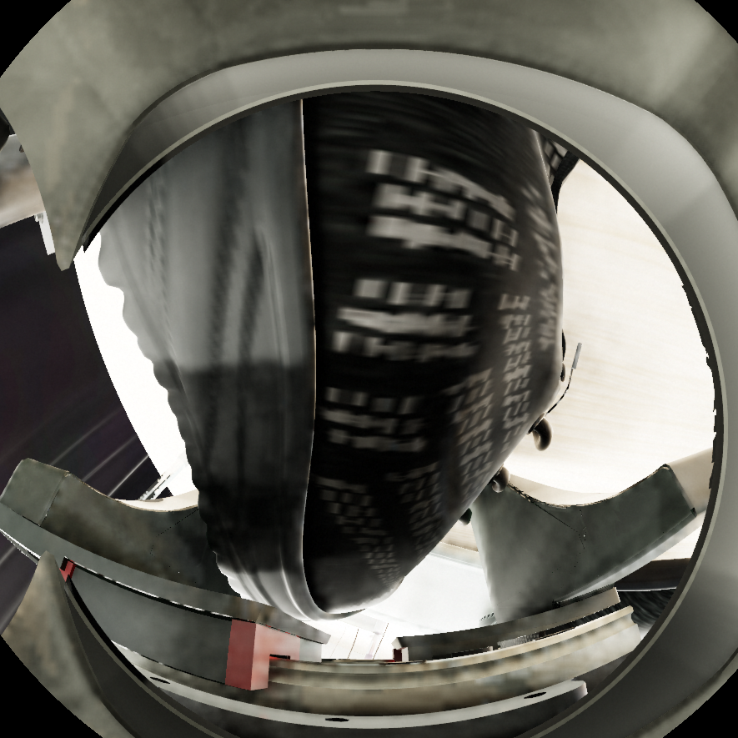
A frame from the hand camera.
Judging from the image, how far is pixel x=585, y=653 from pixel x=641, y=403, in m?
0.125 m.
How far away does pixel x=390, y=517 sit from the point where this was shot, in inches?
2.5 in.
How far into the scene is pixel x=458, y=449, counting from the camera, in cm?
6.3 cm.
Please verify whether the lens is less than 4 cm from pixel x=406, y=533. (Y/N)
N.
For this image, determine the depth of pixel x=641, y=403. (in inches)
4.1 in.
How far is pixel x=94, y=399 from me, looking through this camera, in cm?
95.7 cm.
